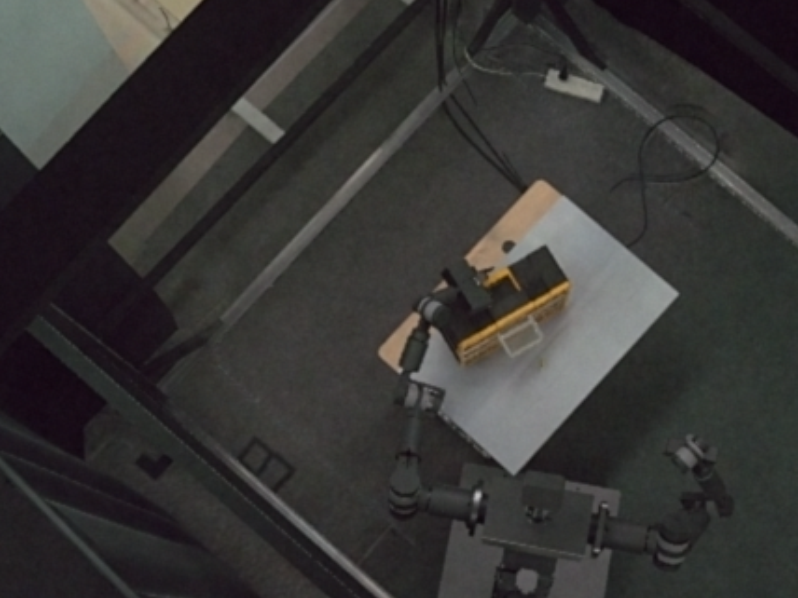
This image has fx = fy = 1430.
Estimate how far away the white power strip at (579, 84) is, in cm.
544.4
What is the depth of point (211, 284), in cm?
534.4
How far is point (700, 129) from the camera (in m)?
5.425
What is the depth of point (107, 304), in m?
4.522
